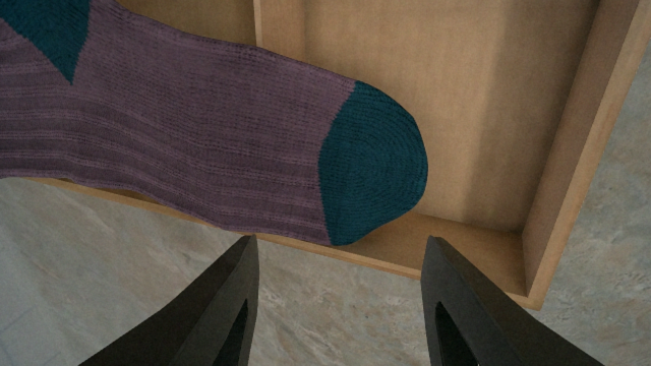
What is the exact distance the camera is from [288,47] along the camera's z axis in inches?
6.38

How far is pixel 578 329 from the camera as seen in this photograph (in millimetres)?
204

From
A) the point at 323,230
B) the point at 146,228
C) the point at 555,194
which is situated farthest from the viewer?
the point at 146,228

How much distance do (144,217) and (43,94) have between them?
11.7cm

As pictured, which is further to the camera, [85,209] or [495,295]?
[85,209]

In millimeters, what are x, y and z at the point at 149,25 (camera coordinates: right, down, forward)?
(-61, -54, 140)

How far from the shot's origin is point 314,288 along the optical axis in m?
0.257

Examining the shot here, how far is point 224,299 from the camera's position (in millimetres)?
69

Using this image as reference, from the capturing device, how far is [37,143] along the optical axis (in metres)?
0.205

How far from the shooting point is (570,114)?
143mm

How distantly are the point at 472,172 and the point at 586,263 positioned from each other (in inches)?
2.72

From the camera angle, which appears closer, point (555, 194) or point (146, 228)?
point (555, 194)

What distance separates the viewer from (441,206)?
192mm

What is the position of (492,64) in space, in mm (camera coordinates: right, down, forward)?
(64, -45, 155)

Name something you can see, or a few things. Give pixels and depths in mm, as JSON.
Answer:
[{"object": "purple sock", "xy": [247, 123], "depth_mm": 151}]

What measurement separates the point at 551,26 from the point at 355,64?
74 mm

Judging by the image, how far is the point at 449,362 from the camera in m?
0.082

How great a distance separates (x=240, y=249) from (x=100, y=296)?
1.110 feet
